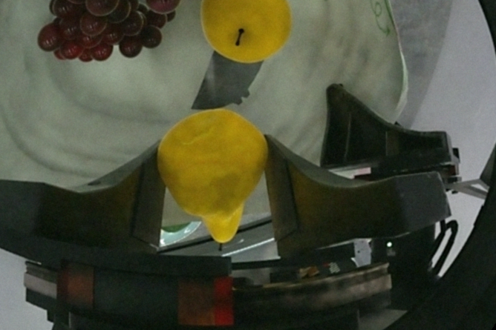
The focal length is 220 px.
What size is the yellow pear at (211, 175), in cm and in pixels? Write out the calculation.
Actual size ≈ 6.1 cm
Edge pixels: (178, 205), (260, 132)
Size in the image = √((260 − 178)² + (205 − 132)²) = 110 px
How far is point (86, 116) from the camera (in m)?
0.202
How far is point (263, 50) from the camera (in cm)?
15.6
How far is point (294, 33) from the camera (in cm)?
21.4
